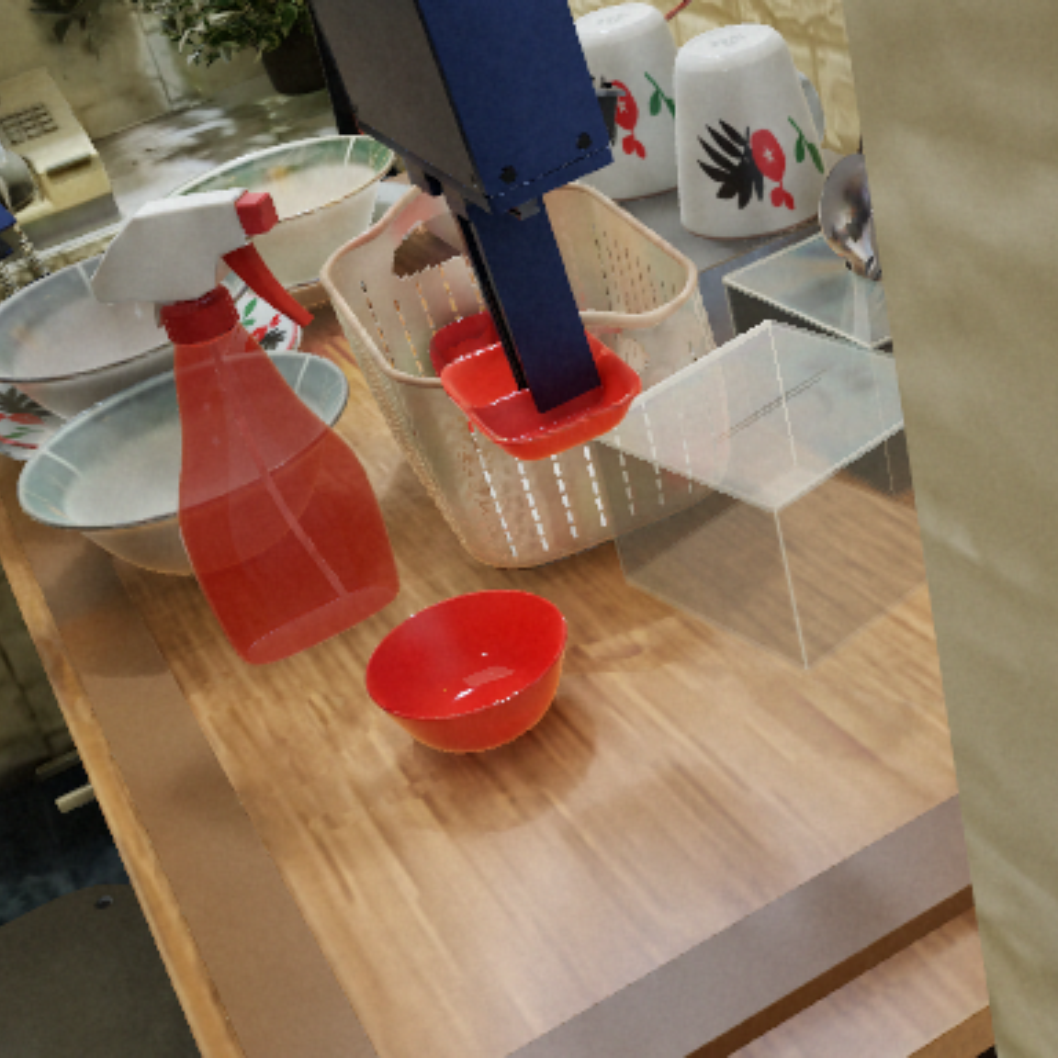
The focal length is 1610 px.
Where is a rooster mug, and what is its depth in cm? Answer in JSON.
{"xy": [731, 130], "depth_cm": 81.4}
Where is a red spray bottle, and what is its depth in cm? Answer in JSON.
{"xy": [249, 494], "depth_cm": 71.7}
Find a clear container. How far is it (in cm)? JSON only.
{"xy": [759, 447], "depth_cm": 66.5}
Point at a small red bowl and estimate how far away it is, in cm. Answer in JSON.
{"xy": [486, 673], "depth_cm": 70.6}
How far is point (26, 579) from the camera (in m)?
0.891
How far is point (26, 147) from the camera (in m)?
1.517
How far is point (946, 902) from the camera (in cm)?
53.6
